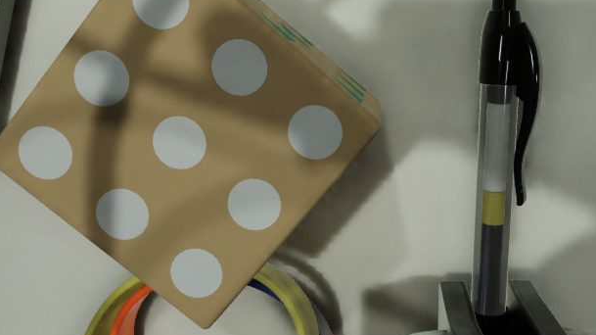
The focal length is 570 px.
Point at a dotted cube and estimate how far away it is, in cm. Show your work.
Position in the image: (242, 132)
Edge pixels: (71, 38), (303, 219)
Size in the image = sqrt((303 - 71)^2 + (219 - 38)^2) = 294 px
Real size ≈ 5.5 cm
Distance from the camera = focal length * real size / size in the image = 570 * 5.5 / 294 = 10.7 cm
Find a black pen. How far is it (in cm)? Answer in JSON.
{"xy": [519, 53], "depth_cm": 13.8}
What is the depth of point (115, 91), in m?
0.107
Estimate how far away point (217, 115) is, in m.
0.108
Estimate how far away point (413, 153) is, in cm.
16.6
